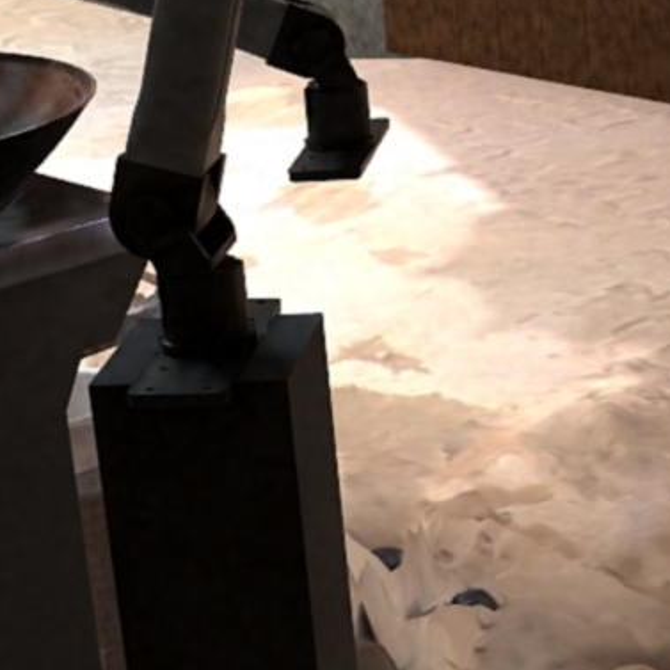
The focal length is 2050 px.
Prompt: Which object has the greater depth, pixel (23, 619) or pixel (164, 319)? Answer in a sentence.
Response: That's pixel (23, 619).

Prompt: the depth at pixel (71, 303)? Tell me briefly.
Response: Maybe 1.81 metres.

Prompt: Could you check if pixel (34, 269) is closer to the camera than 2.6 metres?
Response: Yep

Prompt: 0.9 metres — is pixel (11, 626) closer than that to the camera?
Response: Nope

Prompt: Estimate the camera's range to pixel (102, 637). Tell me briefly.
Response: 2.38 metres, roughly.

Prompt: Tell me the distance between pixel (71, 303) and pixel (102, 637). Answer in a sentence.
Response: I get 0.69 metres.

